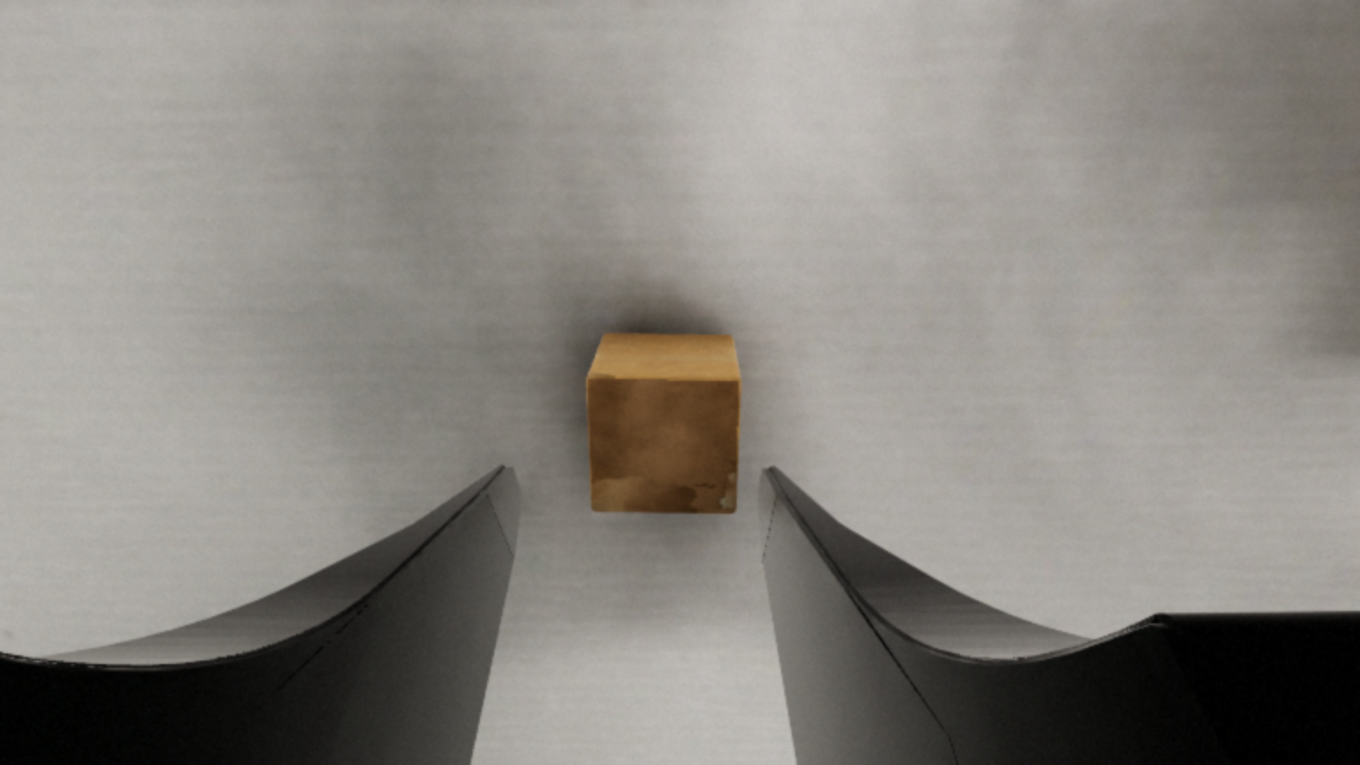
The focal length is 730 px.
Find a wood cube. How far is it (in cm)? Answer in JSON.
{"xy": [687, 450], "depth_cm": 14.0}
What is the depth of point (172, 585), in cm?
18.8
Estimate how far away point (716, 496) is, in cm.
14.3
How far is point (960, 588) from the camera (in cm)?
18.5
